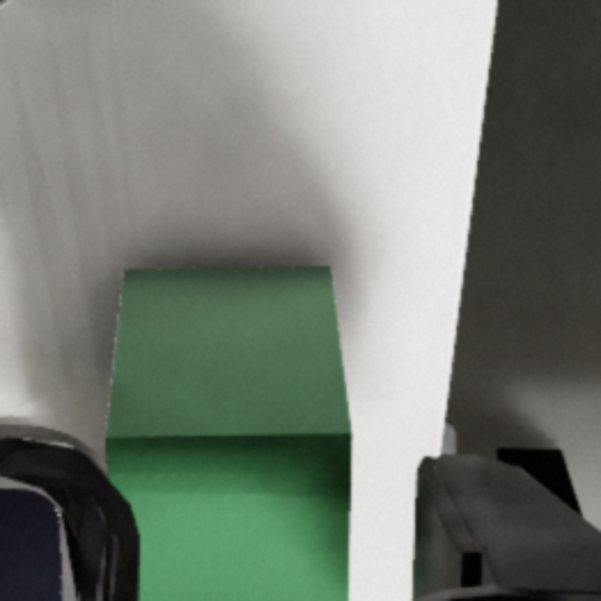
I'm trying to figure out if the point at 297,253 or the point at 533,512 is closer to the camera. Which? The point at 533,512
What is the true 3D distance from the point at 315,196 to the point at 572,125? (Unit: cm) 62.1 centimetres
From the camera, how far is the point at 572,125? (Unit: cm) 80.4 centimetres
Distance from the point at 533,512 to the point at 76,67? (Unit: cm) 7.3 centimetres
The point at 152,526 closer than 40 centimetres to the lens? Yes
